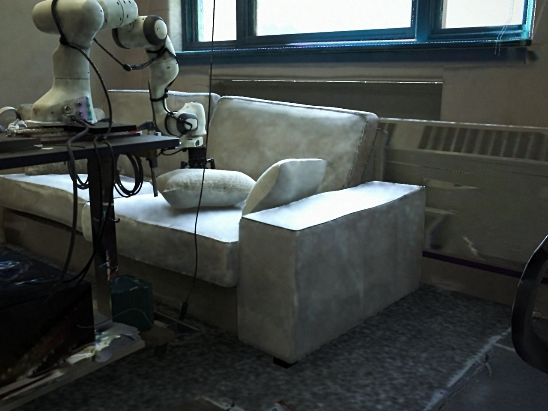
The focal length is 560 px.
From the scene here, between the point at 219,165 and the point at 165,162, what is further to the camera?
the point at 165,162

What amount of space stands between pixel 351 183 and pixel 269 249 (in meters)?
0.651

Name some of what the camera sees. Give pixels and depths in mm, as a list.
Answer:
- thick dark cable (75,177): 1464 mm

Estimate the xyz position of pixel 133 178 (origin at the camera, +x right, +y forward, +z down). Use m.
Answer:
(-0.799, 3.172, -0.153)

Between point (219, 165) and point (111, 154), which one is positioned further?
point (219, 165)

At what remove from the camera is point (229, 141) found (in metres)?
2.677

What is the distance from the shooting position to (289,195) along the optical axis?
1.980 metres

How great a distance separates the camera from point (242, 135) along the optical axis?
2.641 m

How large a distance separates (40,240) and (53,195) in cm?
31.6

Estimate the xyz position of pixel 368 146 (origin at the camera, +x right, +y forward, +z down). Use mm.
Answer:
(393, 2315, -245)

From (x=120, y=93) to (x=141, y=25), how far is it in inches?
54.92

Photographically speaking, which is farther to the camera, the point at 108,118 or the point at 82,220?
the point at 82,220

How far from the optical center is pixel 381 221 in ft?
6.691

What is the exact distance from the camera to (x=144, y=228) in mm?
2096

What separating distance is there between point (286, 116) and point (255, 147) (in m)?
0.204

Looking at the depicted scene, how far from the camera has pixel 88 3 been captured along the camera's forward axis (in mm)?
1685

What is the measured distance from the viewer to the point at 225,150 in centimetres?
268.3

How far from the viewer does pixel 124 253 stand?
2.202 m
